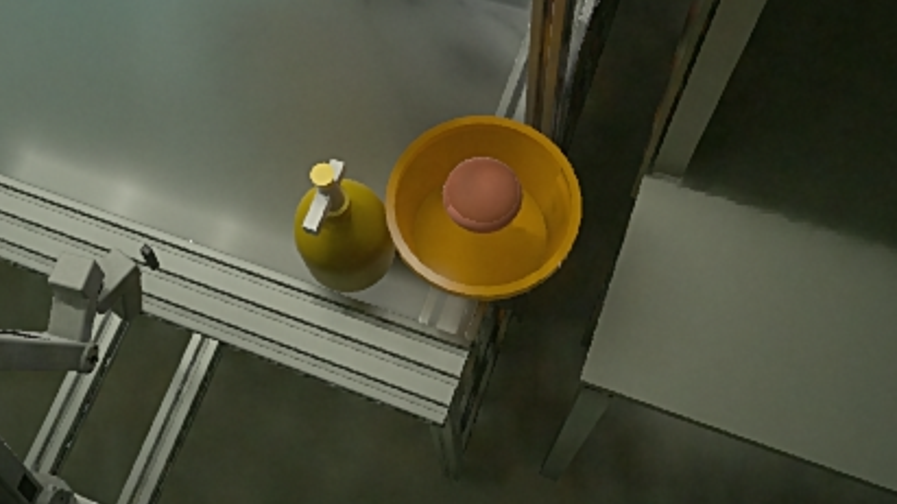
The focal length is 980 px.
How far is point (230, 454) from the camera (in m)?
1.726
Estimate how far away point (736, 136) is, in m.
1.017
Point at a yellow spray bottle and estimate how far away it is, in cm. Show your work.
Location: (337, 252)
Endpoints: (305, 264), (375, 195)
Size in the image = √((375 - 305)² + (264 - 195)²) = 98 px
Real size ≈ 9.6 cm
Distance from the camera = focal length × real size / size in the image = 980 × 9.6 / 98 = 96.0 cm
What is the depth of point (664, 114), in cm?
89.7
